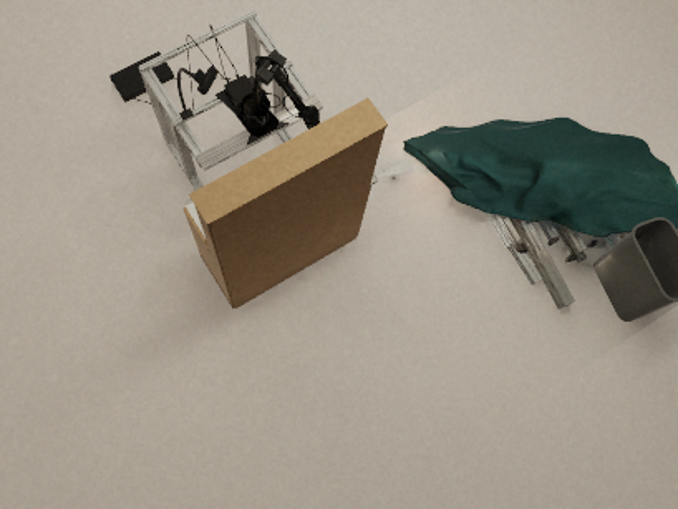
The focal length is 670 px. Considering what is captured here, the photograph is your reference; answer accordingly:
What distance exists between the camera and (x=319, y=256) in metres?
2.84

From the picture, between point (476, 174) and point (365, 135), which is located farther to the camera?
point (476, 174)

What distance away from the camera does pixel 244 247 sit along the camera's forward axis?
2232 mm

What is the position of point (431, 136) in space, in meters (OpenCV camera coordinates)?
(0.407, -0.517, 2.997)

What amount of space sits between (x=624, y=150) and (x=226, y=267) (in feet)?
6.42

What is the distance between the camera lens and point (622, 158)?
122.31 inches

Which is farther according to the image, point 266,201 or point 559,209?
point 559,209

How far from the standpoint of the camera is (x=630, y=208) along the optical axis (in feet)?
9.70

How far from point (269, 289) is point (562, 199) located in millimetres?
1315

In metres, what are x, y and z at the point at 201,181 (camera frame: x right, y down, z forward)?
(-0.603, -0.320, 2.935)

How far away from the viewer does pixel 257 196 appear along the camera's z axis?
1939mm

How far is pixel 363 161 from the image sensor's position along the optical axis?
2.19 m

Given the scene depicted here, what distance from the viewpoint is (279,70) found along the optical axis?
6.860 feet

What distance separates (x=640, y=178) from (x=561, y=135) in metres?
0.40

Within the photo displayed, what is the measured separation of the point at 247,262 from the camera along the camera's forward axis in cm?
238.0

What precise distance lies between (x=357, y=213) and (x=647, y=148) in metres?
1.50

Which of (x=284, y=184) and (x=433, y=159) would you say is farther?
(x=433, y=159)
